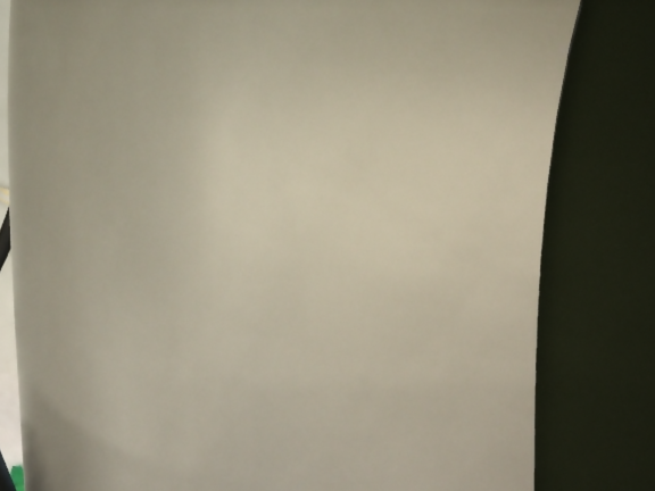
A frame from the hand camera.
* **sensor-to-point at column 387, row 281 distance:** 3.8 inches
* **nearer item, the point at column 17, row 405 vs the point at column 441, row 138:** the point at column 441, row 138
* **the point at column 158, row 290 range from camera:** 3.9 inches
